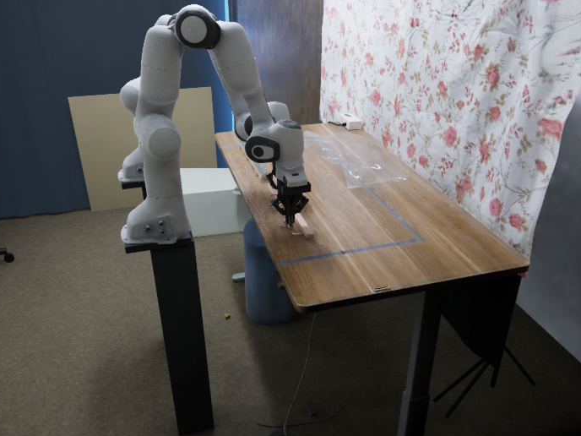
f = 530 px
What's the depth of the clear plastic sheet at 376,166 in this frame? No need to be exact.
208 cm
Looking at this photo, what's the depth of the spot at 411,105? No need to be exact.
223 cm
What's farther from the viewpoint: the spot at 302,271 or the spot at 204,249?
the spot at 204,249
